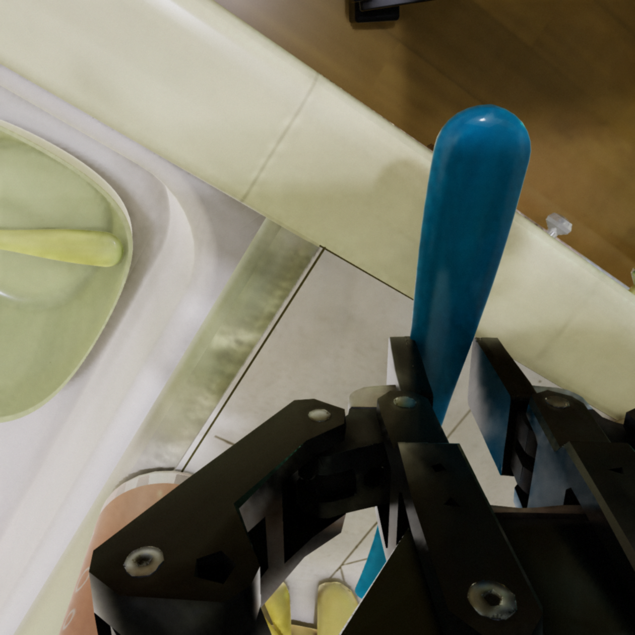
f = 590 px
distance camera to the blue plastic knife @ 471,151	13.6 centimetres.
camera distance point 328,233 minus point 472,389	7.8 centimetres.
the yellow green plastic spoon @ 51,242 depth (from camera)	36.7 centimetres.
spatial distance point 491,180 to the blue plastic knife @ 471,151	0.9 centimetres.
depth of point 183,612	7.8 centimetres.
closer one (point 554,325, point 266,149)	Point 266,149.
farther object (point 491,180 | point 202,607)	Point 491,180.
